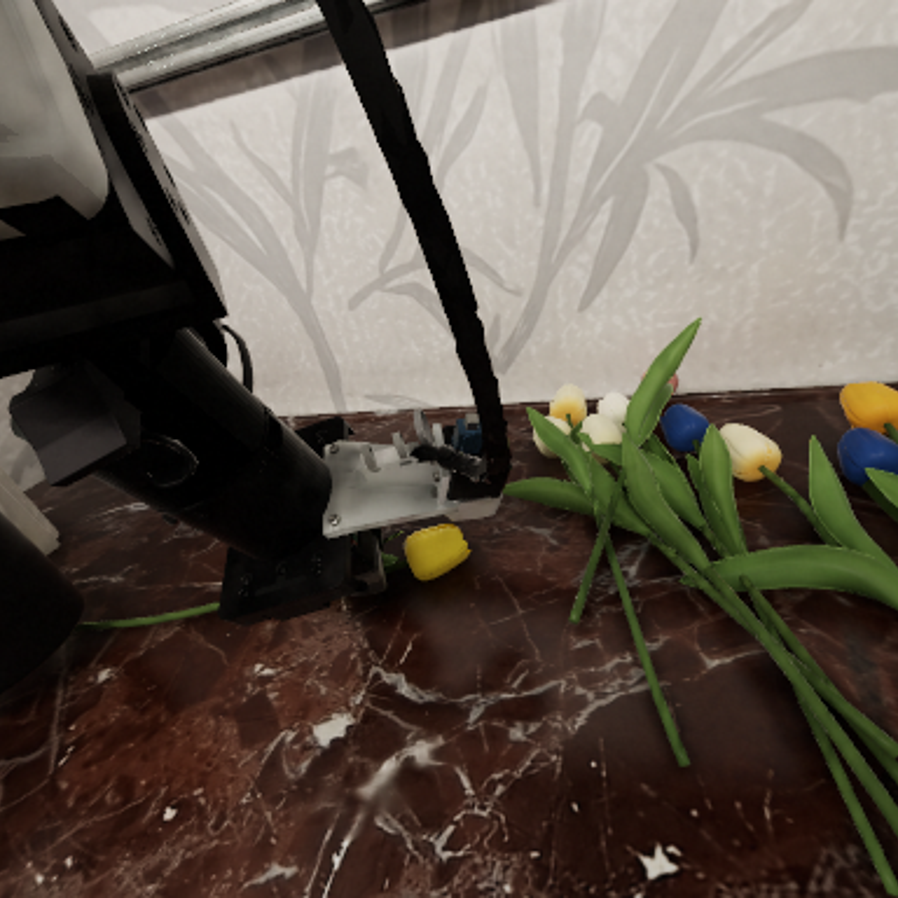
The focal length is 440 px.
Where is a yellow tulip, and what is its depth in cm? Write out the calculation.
Pixel: (443, 555)
Opposite edges: (414, 533), (436, 577)
Apparent size = √((436 − 414)² + (577 − 533)²) = 49 px
Physical size ≈ 3.3 cm
Depth = focal length × physical size / apparent size = 440 × 3.3 / 49 = 29.6 cm
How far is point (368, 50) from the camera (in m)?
0.075
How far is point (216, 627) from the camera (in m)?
0.302
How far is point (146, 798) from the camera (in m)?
0.216
